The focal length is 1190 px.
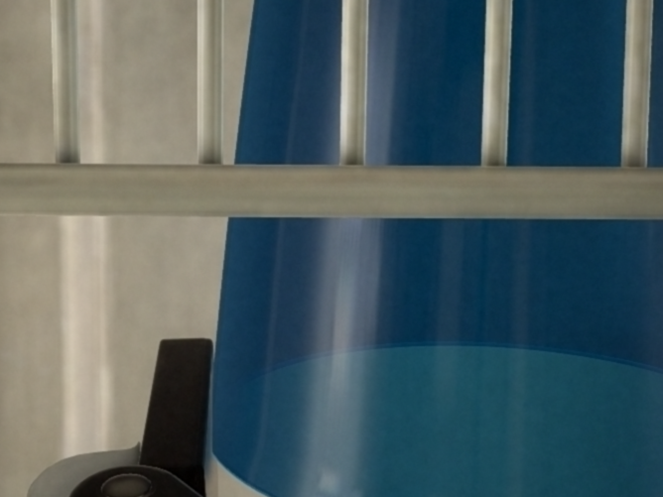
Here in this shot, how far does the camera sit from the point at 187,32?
226mm

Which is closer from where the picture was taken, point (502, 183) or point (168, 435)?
point (502, 183)

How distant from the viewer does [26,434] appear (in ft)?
0.797

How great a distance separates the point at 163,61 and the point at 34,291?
5.4 centimetres

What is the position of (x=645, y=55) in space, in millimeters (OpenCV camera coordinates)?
(29, -18, 110)

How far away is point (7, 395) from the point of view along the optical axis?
0.242 meters

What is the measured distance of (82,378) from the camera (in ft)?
0.784

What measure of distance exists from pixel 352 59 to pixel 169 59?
0.125 meters

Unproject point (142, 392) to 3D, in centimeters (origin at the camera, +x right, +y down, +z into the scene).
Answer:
(-3.8, 2.9, 23.7)

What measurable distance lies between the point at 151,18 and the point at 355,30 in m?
0.126

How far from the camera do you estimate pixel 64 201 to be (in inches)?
4.13

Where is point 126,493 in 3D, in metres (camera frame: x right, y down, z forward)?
(-0.019, 0.023, 0.113)

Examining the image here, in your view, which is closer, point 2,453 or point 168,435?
point 168,435

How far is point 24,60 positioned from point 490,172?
14.7 centimetres

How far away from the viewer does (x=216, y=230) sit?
0.764ft

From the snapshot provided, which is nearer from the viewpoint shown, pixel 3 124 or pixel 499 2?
pixel 499 2

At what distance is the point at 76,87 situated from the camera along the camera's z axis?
0.354 feet

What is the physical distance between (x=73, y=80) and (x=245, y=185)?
0.019 meters

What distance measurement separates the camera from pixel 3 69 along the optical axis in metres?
0.231

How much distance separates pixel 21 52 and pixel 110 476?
135 mm

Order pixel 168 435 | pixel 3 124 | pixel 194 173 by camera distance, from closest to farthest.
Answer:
pixel 194 173 < pixel 168 435 < pixel 3 124

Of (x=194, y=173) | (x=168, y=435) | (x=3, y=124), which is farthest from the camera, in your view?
(x=3, y=124)

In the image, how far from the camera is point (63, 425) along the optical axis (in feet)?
0.797
